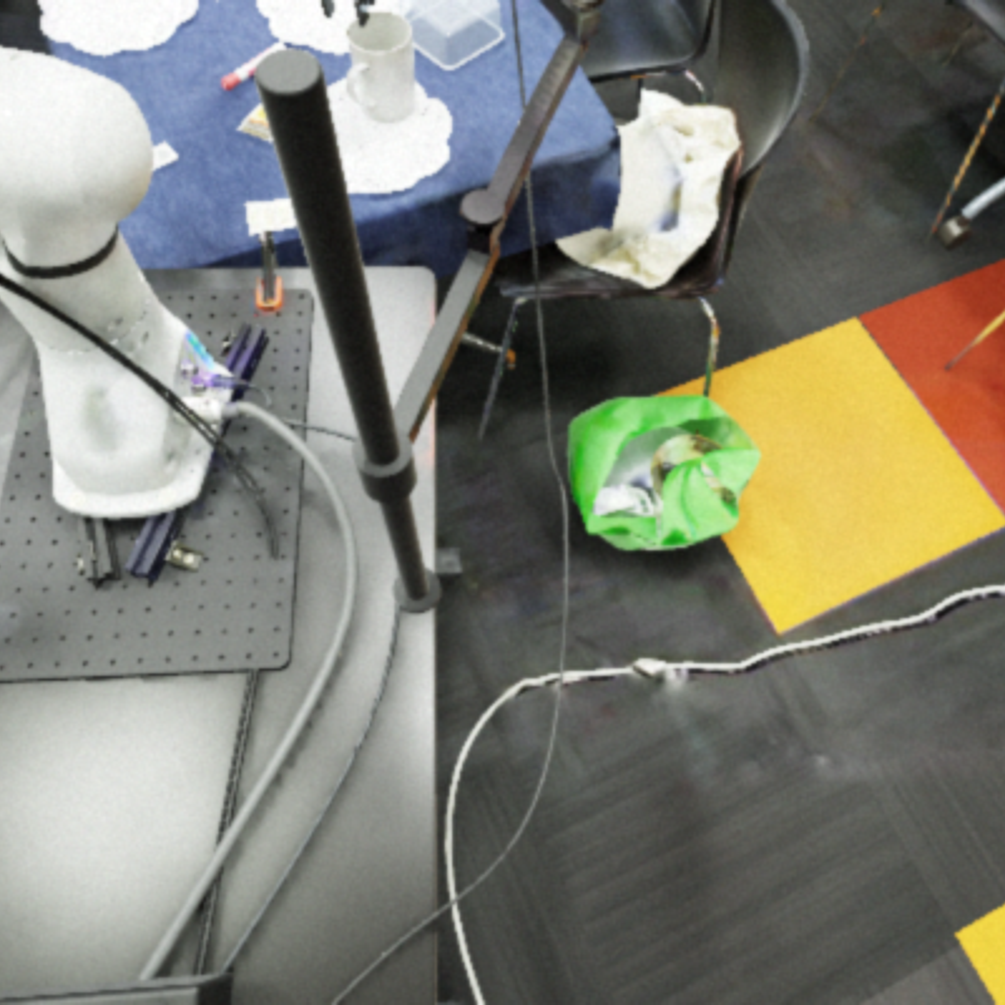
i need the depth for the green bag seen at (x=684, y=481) The camera is 5.2 feet from the green bag seen at (x=684, y=481).
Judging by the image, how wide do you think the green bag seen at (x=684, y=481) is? I'd put it at 1.2 feet.
